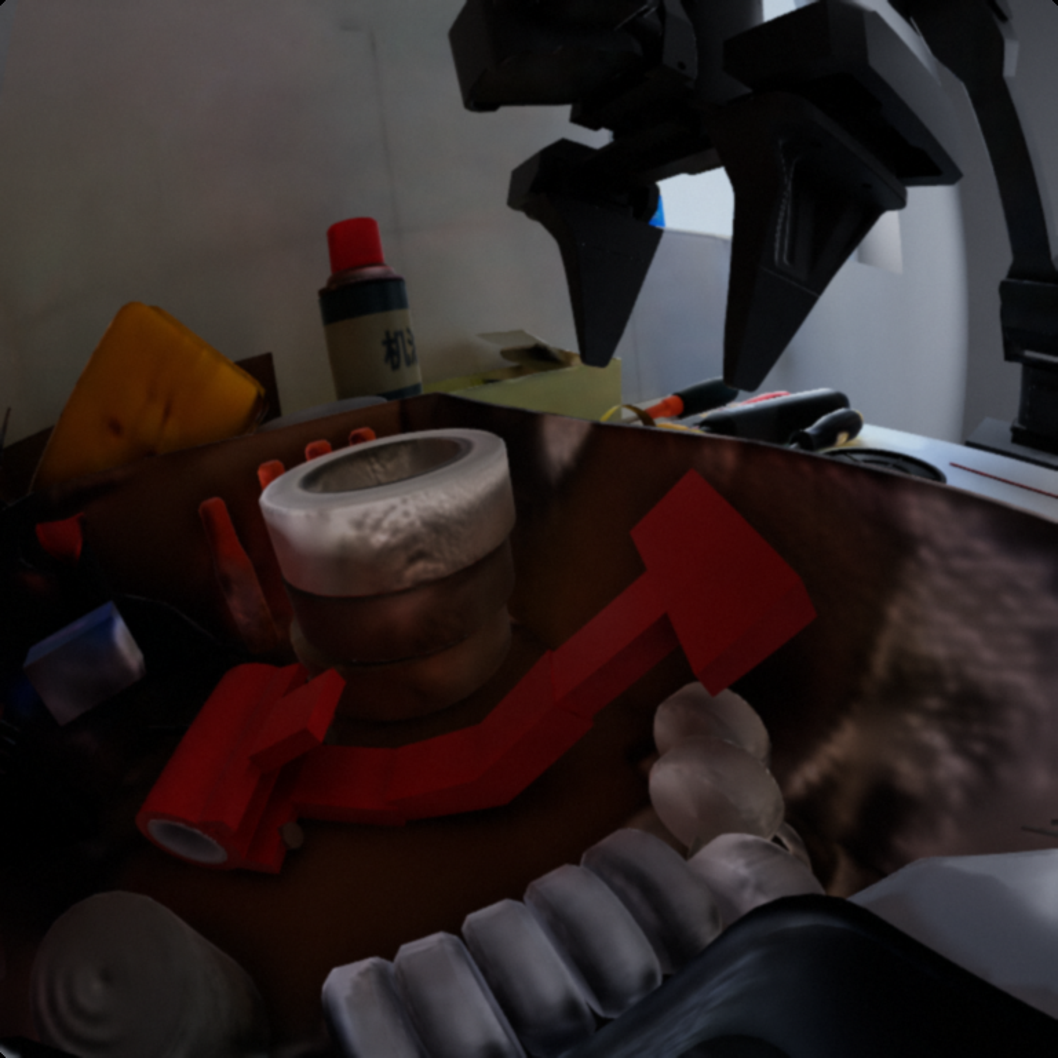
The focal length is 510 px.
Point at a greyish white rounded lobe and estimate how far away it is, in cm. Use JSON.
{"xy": [737, 784], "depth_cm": 7.6}
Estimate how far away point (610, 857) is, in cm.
6.8
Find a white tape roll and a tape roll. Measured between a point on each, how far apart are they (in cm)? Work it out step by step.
White tape roll: pixel (386, 544), depth ≈ 11.8 cm
Tape roll: pixel (434, 602), depth ≈ 13.0 cm
Difference in the image plane ≈ 1.8 cm
Depth difference = 13.0 − 11.8 = 1.2 cm
Distance = √(difference in the image plane² + depth difference²) = √(1.8² + 1.2²) = 2.2 cm
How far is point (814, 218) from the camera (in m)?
0.108
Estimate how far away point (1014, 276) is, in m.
0.243
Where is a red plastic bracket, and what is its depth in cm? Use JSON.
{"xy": [729, 586], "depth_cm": 7.4}
